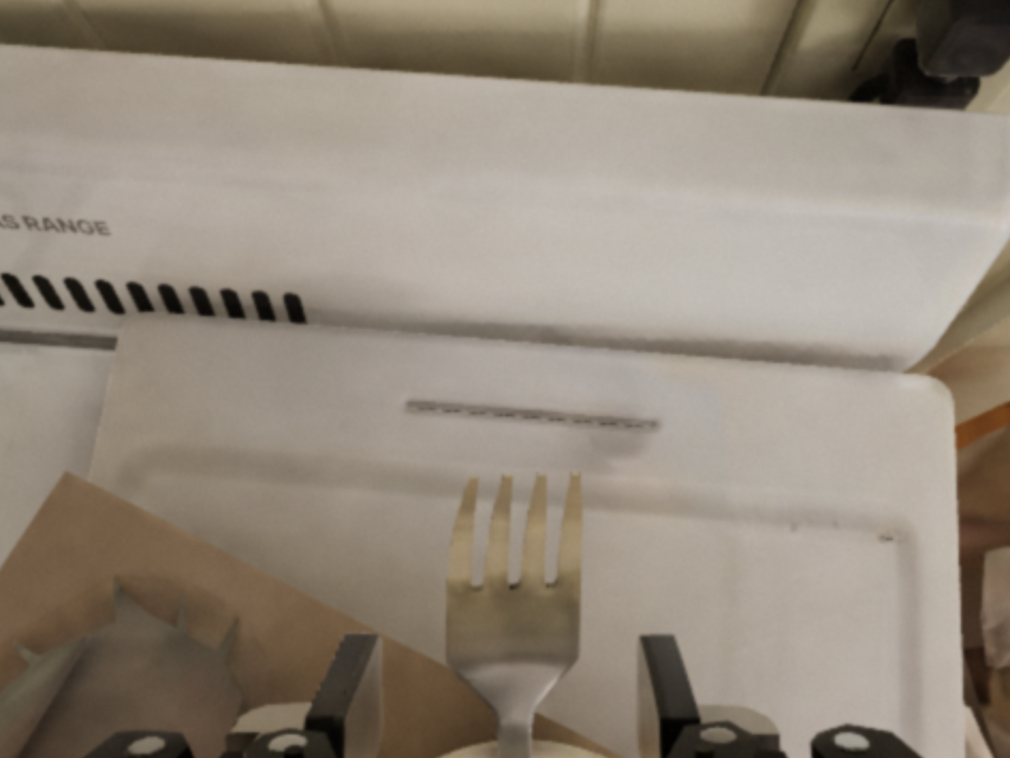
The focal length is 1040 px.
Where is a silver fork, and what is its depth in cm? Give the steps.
Pixel: (492, 624)
Edge pixels: (446, 619), (580, 619)
Size in the image = 580 - 446 = 134 px
Actual size ≈ 2.7 cm
Depth = focal length × actual size / size in the image = 1040 × 2.7 / 134 = 21.0 cm
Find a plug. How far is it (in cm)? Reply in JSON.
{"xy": [1004, 3], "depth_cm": 26.8}
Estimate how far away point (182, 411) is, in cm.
35.0
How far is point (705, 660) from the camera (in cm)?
32.9
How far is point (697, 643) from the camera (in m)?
0.330
